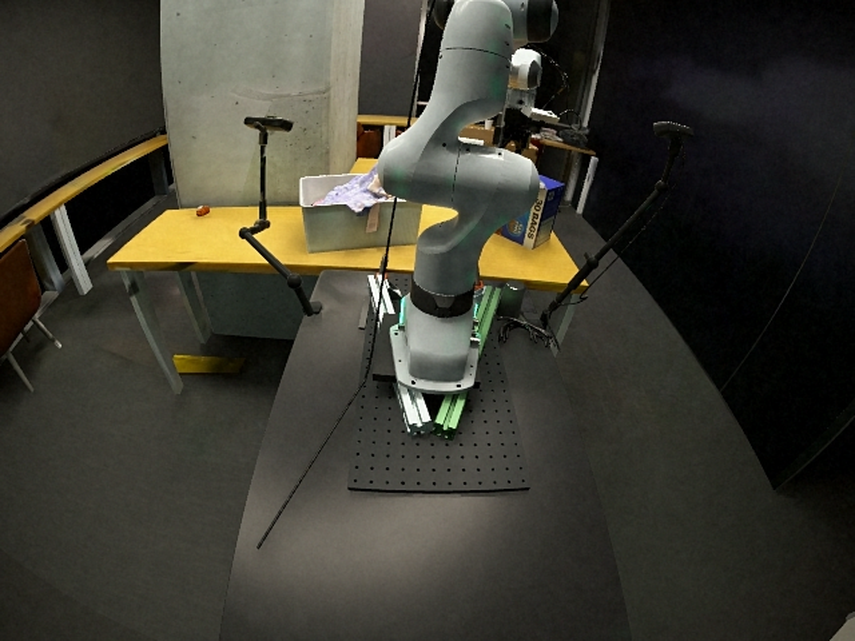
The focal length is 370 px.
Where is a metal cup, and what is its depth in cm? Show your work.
Location: (516, 295)
Opposite edges: (507, 316), (514, 279)
Span in pixels = sqrt((514 - 507)**2 + (316 - 279)**2) = 38 px
True span ~ 9.5 cm
Distance from the camera = focal length * true span / span in pixels = 370 * 9.5 / 38 = 92.5 cm
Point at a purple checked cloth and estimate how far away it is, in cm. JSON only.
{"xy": [356, 192], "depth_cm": 107.4}
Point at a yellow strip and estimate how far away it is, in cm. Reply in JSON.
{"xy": [203, 363], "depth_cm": 159.1}
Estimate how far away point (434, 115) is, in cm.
46.7
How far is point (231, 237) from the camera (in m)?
1.154
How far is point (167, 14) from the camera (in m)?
0.795
